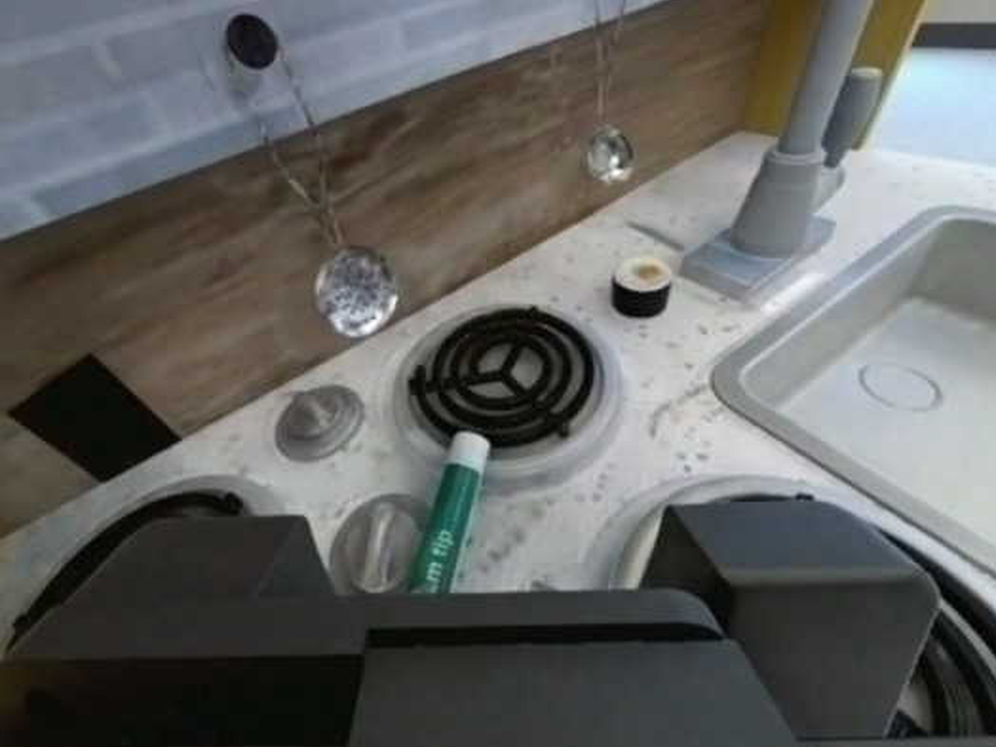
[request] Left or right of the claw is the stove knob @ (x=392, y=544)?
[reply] left
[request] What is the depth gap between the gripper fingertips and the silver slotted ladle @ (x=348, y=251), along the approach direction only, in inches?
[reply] approx. 4.9 inches
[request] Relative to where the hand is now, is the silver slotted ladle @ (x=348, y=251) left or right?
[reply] left
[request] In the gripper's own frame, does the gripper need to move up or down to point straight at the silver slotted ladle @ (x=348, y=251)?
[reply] up
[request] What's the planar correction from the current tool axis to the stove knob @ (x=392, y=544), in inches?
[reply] left by 1.5 inches, down by 0.8 inches
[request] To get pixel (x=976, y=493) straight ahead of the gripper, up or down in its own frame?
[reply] down
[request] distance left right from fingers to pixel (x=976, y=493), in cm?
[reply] right by 26.8 centimetres
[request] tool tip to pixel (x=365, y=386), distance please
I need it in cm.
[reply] approx. 15.9 centimetres
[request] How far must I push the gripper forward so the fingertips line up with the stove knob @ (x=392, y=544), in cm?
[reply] approx. 4.0 centimetres
